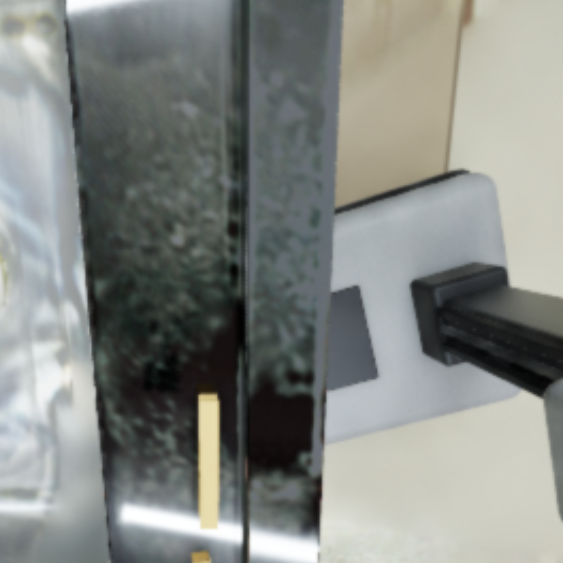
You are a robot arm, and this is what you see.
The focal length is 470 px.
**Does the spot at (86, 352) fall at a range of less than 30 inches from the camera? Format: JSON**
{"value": true}

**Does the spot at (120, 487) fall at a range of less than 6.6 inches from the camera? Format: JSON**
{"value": false}

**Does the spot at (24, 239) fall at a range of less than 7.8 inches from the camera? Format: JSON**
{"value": false}

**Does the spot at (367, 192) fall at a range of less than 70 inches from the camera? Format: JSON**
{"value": true}

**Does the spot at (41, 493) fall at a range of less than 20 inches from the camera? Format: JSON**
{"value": true}

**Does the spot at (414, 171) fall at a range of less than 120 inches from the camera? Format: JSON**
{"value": true}

